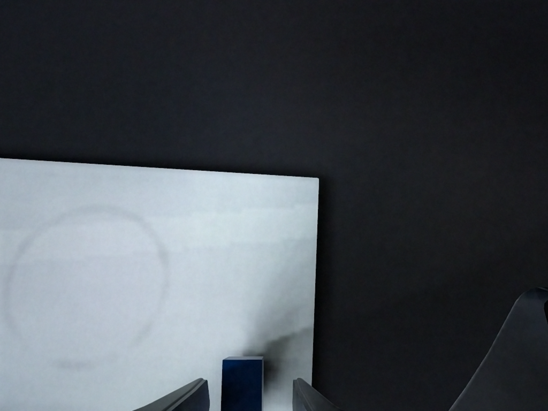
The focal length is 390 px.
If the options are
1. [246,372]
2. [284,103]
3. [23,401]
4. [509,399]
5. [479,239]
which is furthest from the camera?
[284,103]

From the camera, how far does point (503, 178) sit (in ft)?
0.565

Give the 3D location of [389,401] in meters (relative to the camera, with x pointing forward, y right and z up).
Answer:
(0.145, 0.043, -0.073)

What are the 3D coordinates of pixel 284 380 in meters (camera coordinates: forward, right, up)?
(0.141, 0.004, -0.063)

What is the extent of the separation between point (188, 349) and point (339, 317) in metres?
0.060

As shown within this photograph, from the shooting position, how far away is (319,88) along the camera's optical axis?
18.7 centimetres

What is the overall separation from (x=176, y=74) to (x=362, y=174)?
0.102m

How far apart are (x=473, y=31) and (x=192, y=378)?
208mm

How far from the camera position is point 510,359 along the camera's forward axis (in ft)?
0.054

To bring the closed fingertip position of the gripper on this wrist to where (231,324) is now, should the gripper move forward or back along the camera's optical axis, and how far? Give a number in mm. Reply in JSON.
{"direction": "forward", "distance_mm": 29}

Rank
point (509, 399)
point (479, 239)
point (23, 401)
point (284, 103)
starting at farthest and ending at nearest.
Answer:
point (284, 103) > point (479, 239) > point (23, 401) > point (509, 399)

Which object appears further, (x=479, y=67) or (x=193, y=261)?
(x=479, y=67)

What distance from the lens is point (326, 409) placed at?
0.077m

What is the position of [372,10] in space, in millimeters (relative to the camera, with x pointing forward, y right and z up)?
(201, 51, 101)

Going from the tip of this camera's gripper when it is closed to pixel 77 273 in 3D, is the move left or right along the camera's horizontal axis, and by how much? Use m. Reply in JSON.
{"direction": "left", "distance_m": 0.070}

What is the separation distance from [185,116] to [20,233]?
8.5 cm

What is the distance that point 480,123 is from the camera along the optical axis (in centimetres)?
18.1

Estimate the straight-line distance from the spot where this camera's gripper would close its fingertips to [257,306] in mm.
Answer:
35

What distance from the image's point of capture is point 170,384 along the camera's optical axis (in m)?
0.140

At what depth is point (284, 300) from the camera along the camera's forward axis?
14.9 centimetres

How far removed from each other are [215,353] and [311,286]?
0.143 feet

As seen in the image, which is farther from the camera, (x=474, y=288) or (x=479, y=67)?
(x=479, y=67)

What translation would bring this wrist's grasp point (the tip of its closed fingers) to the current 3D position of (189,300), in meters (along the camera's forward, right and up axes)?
(0.032, -0.025, 0.020)

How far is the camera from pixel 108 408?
13.8 cm

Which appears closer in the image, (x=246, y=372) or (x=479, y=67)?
(x=246, y=372)

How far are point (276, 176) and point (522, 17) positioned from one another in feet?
0.512

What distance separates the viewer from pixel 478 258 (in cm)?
16.1
